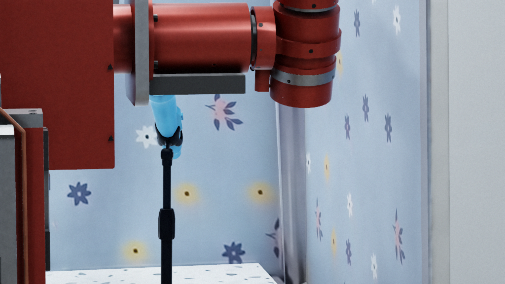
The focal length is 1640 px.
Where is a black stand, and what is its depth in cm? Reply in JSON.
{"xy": [168, 236], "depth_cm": 231.3}
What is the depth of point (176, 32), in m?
1.84
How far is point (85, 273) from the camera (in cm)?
259.8
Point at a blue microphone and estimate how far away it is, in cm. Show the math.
Position in the image: (165, 114)
Edges: (153, 117), (180, 109)
Size in pixels = sqrt((180 - 153)^2 + (117 - 109)^2) = 28 px
Actual size ≈ 3.9 cm
Depth = focal length * actual size / size in pixels = 1640 * 3.9 / 28 = 228.4 cm
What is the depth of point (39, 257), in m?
1.68
